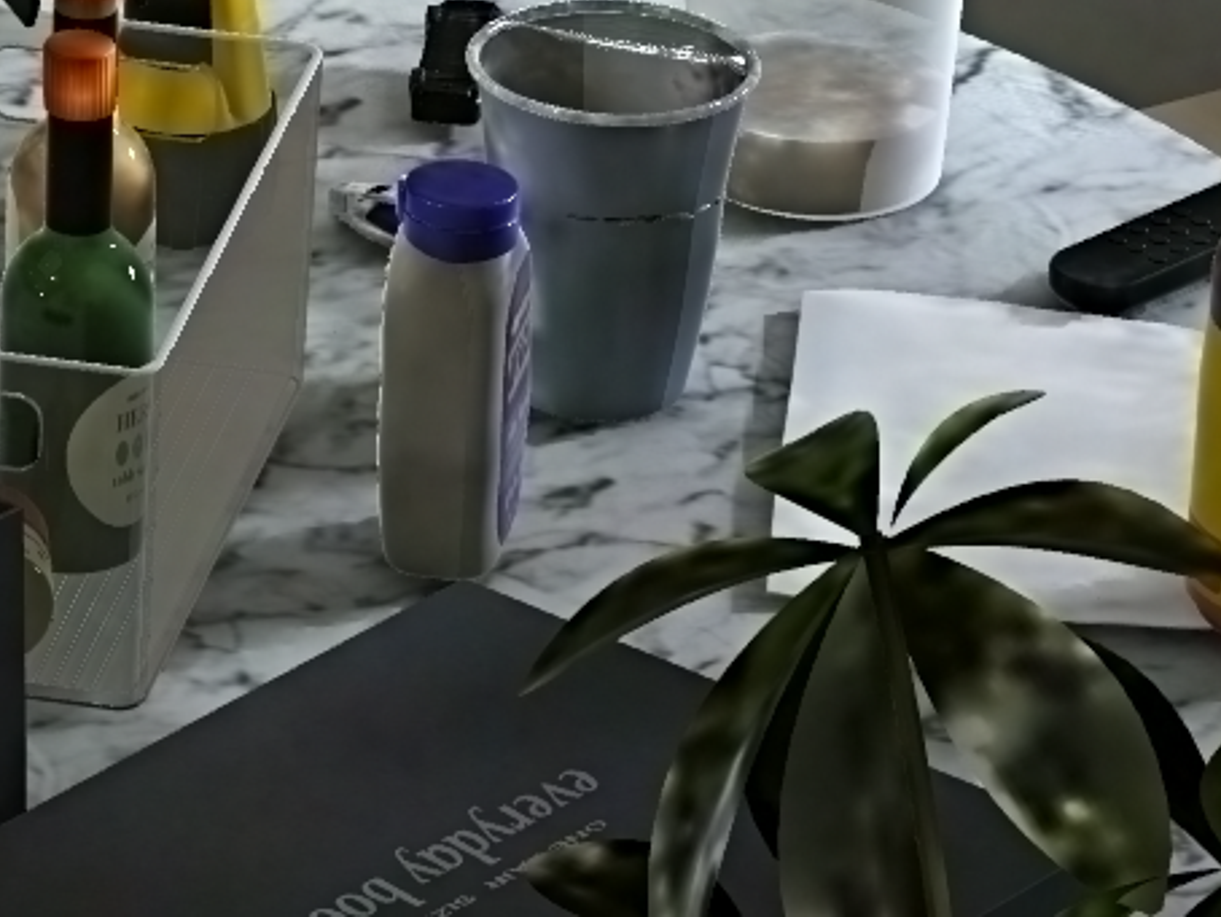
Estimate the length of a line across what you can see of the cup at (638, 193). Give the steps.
True size ≈ 13.7 cm
Endpoints: (602, 0), (677, 400)
Apparent size = √((677 - 602)² + (400 - 0)²) = 407 px
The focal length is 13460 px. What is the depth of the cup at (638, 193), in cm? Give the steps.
Depth = focal length × true size / apparent size = 13460 × 13.7 / 407 = 453.1 cm
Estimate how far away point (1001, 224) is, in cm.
467.6
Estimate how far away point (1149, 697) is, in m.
3.78
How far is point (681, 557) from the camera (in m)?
3.72
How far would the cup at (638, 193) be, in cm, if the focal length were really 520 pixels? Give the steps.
Depth = focal length × true size / apparent size = 520 × 13.7 / 407 = 17.5 cm
